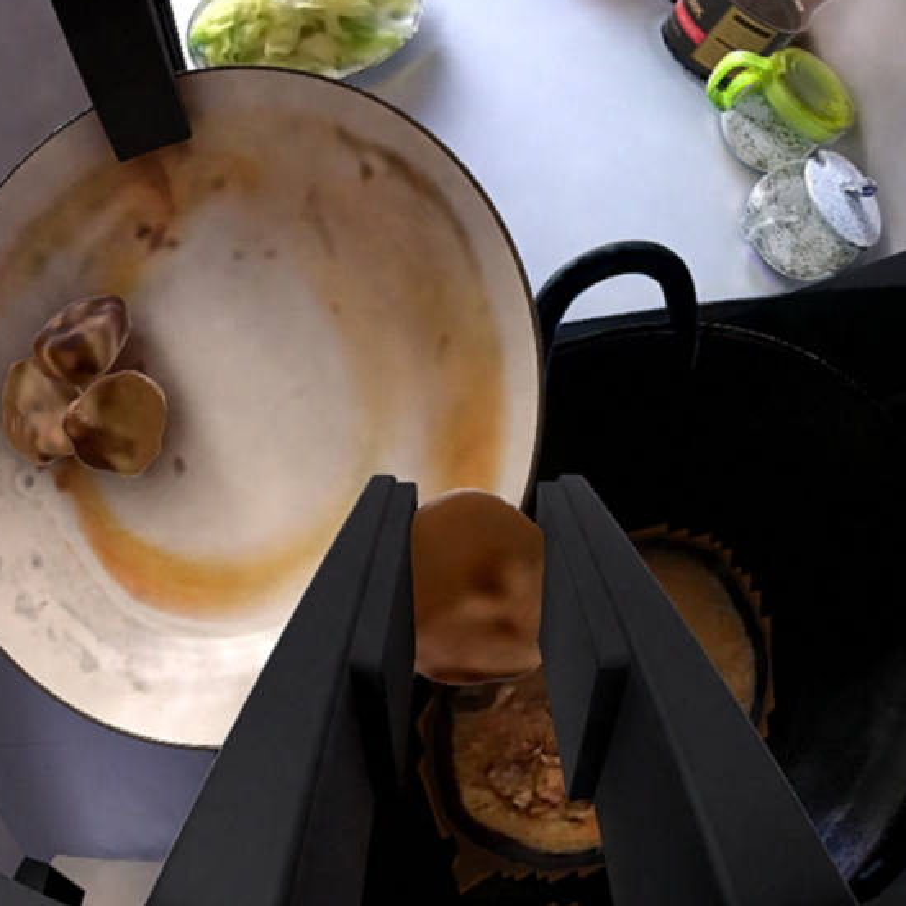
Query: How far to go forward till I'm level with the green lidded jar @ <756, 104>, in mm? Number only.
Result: 314
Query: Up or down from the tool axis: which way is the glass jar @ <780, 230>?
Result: up
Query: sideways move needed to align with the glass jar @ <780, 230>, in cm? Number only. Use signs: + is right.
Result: 24
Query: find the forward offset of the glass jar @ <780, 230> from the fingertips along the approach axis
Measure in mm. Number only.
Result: 290
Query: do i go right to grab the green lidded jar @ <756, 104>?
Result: Yes
